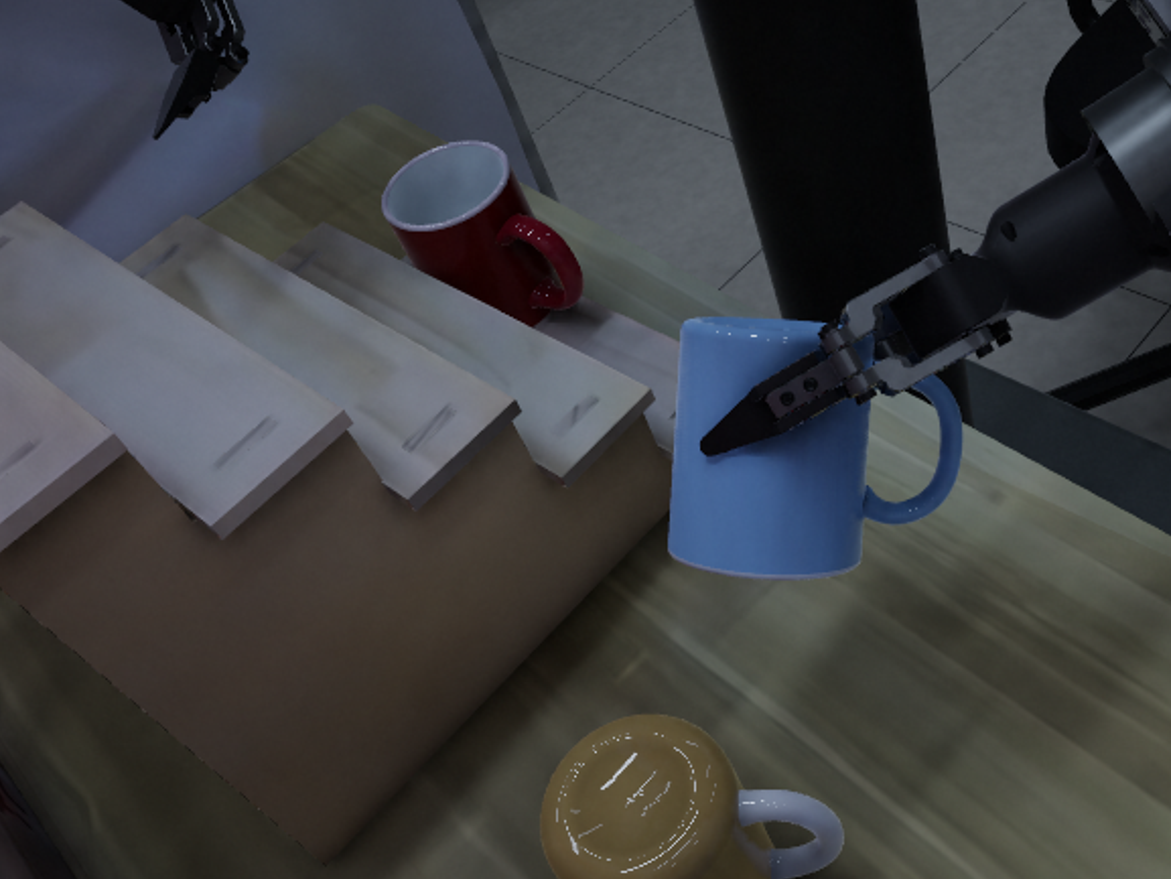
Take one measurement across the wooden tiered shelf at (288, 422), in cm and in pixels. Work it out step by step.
Real size ≈ 32.4 cm
Edges: (53, 221), (543, 639)
Size in pixels = √((543 - 53)² + (639 - 221)²) = 644 px
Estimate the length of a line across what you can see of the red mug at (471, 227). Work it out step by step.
Real size ≈ 12.2 cm
Edges: (421, 154), (537, 323)
Size in pixels = √((537 - 421)² + (323 - 154)²) = 205 px
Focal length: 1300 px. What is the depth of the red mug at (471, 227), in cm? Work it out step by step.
Distance = focal length · real size / size in pixels = 1300 · 12.2 / 205 = 77.4 cm
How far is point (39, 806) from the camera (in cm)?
71.2
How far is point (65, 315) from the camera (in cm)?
60.8
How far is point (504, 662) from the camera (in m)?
0.696
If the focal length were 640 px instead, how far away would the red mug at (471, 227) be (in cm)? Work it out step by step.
Distance = focal length · real size / size in pixels = 640 · 12.2 / 205 = 38.1 cm
